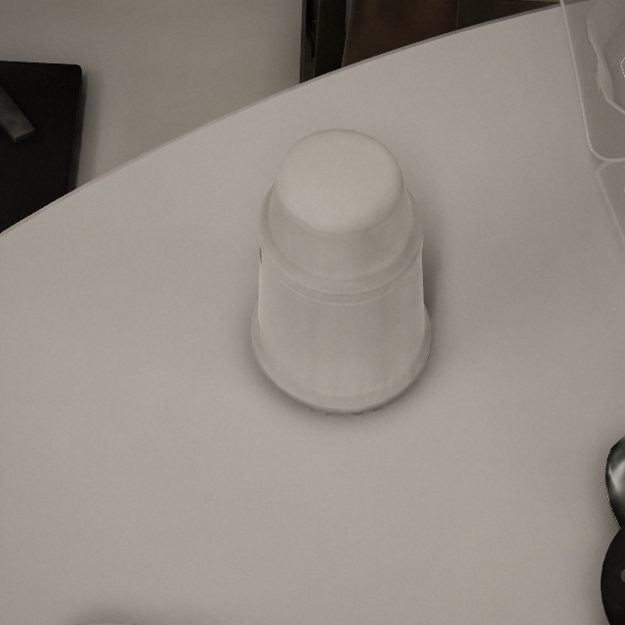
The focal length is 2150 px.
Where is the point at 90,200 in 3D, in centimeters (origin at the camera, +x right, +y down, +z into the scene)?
(-5.9, -3.0, 56.9)

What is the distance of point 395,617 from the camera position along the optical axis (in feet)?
1.674

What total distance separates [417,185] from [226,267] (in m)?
0.057

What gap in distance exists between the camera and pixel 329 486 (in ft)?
1.731

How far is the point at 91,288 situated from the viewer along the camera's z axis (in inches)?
21.88

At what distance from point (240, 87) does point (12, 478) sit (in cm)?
52.1

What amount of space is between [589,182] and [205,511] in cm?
13.9

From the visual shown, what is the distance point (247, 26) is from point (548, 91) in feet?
1.566

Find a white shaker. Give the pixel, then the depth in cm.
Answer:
(327, 270), 49.2 cm

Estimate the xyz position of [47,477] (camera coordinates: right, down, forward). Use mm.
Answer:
(-65, 40, 528)

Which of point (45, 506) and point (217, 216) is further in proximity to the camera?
point (217, 216)

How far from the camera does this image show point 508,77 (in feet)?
1.940

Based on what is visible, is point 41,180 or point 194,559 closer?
point 194,559

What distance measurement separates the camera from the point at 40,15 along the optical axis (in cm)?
106.8

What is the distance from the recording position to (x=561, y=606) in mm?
512

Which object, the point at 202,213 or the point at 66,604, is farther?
the point at 202,213

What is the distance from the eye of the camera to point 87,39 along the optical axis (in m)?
1.057

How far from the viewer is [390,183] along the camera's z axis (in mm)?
487

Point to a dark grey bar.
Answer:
[11, 110]
